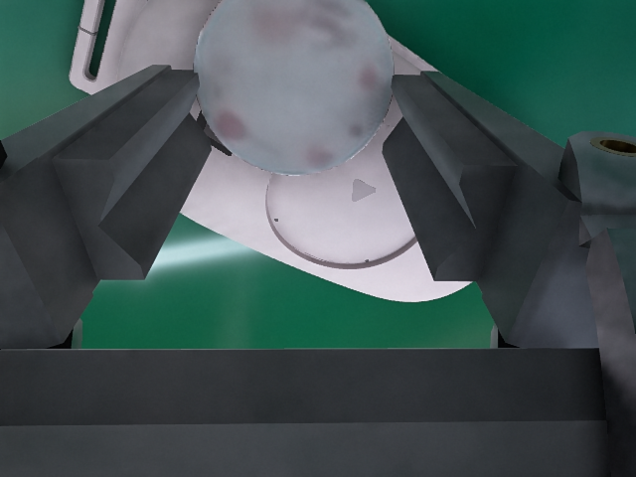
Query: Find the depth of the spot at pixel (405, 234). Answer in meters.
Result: Maybe 0.146 meters.
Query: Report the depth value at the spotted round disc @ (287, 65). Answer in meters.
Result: I'd estimate 0.095 meters.
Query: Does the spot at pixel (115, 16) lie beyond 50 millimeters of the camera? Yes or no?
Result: Yes
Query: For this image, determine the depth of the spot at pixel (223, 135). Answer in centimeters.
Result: That's 10.5 centimeters.
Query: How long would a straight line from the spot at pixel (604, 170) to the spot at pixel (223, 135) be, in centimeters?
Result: Just about 8.8 centimeters.
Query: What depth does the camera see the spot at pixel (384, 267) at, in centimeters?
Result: Around 15.4 centimeters.
